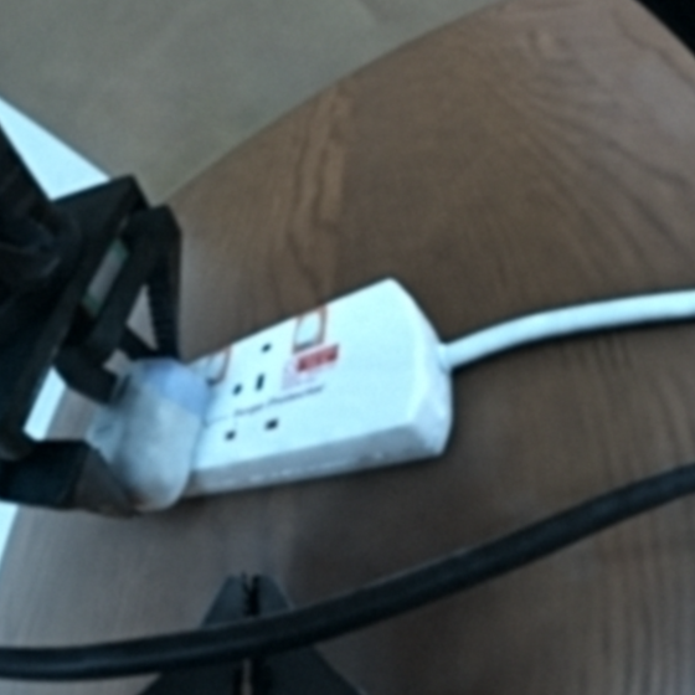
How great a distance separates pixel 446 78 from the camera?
316mm

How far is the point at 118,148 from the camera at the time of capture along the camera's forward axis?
0.525 metres

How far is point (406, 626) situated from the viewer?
121mm

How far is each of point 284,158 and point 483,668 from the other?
40.6cm

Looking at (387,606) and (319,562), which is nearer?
(387,606)

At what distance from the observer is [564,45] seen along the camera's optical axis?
256 mm

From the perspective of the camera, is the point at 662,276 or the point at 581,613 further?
the point at 662,276

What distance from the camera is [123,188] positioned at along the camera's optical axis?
13.5 centimetres

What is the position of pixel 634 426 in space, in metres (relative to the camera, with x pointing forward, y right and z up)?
(0.119, 0.086, -0.020)

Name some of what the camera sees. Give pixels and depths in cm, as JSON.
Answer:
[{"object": "white power strip", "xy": [330, 376], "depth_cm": 16.4}]

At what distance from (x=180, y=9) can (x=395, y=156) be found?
317 mm

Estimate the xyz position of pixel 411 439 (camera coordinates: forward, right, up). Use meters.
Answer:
(0.142, 0.020, -0.028)

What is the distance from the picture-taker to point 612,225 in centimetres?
16.2

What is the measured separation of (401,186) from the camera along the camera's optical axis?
26.1 centimetres

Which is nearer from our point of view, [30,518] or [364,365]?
[364,365]

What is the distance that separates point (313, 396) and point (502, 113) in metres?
0.208

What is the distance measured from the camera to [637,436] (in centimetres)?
11.7

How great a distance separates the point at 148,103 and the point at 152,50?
0.243 feet
